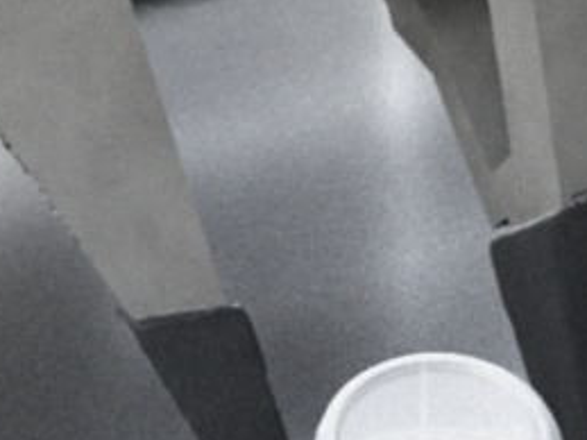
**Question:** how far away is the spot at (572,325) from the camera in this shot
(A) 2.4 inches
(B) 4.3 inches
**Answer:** B

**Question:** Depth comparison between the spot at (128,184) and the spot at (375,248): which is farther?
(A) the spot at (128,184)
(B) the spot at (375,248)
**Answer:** B

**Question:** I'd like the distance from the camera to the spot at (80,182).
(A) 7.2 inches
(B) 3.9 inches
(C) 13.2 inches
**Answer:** B

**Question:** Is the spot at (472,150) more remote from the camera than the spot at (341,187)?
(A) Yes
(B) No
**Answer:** B

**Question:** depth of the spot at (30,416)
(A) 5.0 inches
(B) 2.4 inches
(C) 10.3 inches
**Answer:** C

